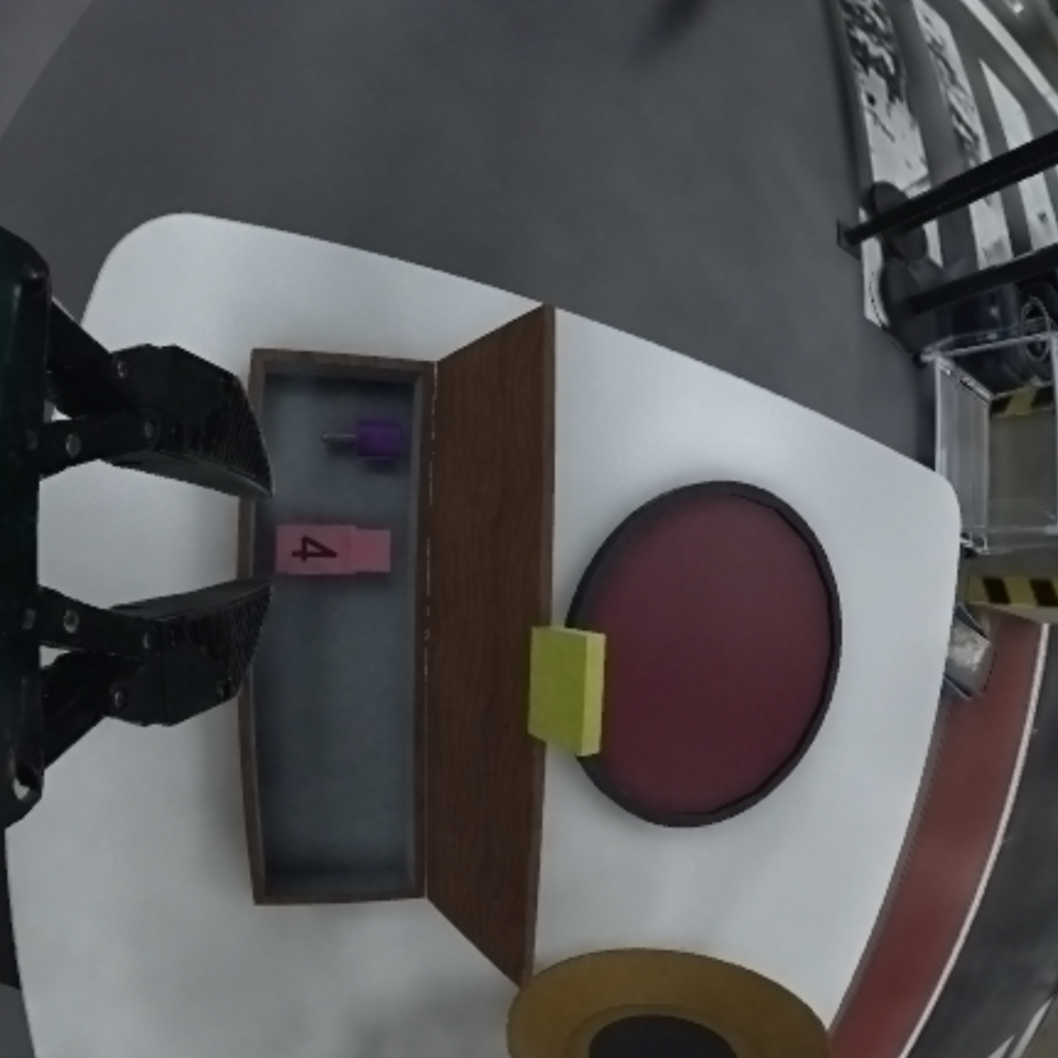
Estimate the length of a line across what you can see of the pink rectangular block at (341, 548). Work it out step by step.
Physical size ≈ 4.7 cm
Endpoints: (274, 548), (390, 548)
Size in pixels = 390 − 274 = 116 px
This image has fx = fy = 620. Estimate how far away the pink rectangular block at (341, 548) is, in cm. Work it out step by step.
Depth = focal length × physical size ÷ size in pixels = 620 × 4.7 ÷ 116 = 25.1 cm
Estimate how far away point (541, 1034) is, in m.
0.221
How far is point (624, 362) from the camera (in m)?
0.309
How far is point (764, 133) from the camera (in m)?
1.403
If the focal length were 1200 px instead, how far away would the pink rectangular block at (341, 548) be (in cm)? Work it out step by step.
Depth = focal length × physical size ÷ size in pixels = 1200 × 4.7 ÷ 116 = 48.6 cm
